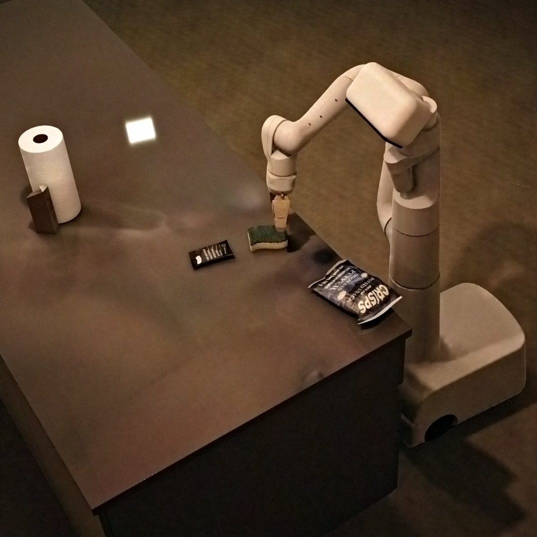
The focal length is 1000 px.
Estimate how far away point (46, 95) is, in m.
3.406
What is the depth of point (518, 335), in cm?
333.3
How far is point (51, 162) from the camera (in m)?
2.780
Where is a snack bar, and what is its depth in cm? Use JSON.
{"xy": [220, 252], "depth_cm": 282.0}
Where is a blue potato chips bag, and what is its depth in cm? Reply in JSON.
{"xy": [373, 295], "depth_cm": 265.7}
